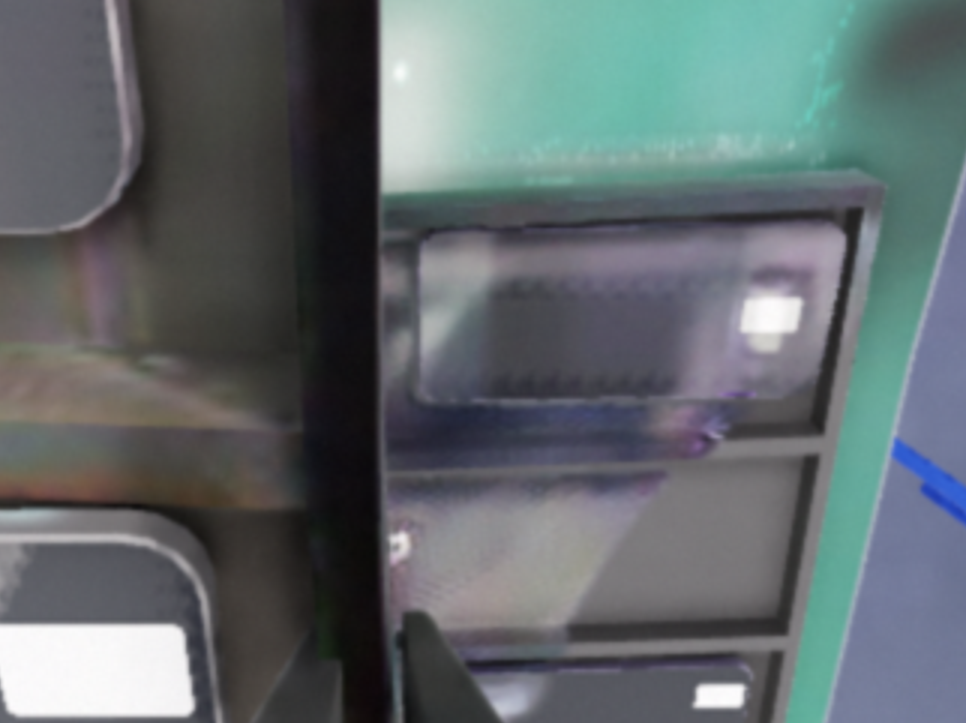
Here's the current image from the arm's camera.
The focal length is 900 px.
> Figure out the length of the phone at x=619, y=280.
16.2 centimeters.
